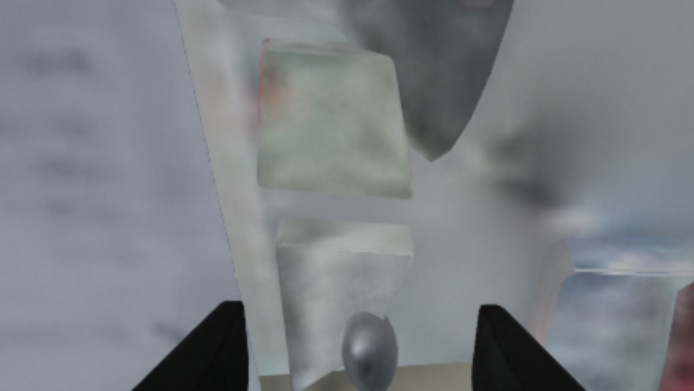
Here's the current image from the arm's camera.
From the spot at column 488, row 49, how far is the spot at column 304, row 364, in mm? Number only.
77
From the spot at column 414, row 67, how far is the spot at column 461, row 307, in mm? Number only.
59
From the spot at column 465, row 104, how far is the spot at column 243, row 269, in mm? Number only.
58
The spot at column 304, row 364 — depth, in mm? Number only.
170
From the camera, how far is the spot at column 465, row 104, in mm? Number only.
140
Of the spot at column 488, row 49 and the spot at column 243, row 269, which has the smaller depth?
spot at column 488, row 49
